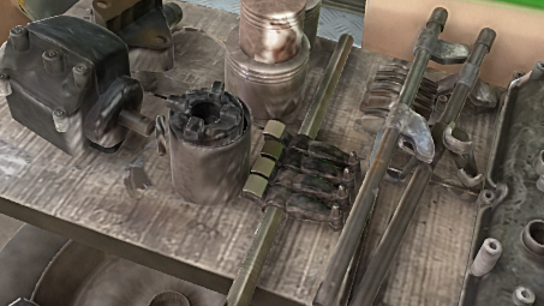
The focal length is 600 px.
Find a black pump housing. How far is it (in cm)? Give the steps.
Position in the image: (63, 67)
Opposite edges: (9, 111), (172, 46)
Size in the image = √((172 − 9)² + (111 − 46)²) = 175 px
Real size ≈ 13.8 cm
Distance = focal length × real size ÷ size in the image = 600 × 13.8 ÷ 175 = 47.3 cm
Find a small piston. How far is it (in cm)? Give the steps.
Position in the image: (263, 21)
Opposite edges: (240, 19), (303, 22)
Size in the image = √((303 − 240)² + (22 − 19)²) = 63 px
Real size ≈ 5.4 cm
Distance = focal length × real size ÷ size in the image = 600 × 5.4 ÷ 63 = 51.4 cm
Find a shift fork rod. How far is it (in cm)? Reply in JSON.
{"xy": [390, 243], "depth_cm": 44.8}
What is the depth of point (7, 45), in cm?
45.2
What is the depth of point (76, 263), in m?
0.863
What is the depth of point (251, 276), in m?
0.420
